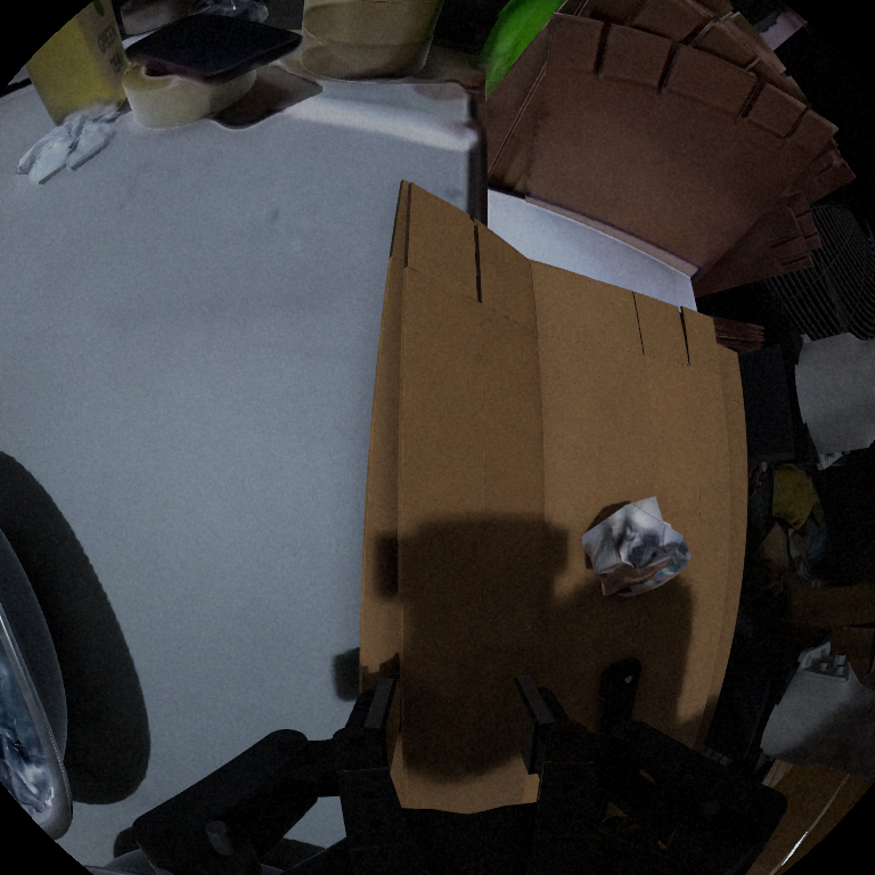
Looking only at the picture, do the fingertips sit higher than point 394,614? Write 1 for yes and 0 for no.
0
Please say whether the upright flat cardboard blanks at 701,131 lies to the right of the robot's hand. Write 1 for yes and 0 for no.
1
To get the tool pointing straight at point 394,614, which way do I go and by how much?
3 cm left, then 3 cm up
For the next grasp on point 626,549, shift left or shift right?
right
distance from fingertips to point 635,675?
approx. 18 cm
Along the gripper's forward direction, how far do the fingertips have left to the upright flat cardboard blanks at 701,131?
approx. 2 cm
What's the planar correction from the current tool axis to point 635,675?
14 cm right, then 6 cm down
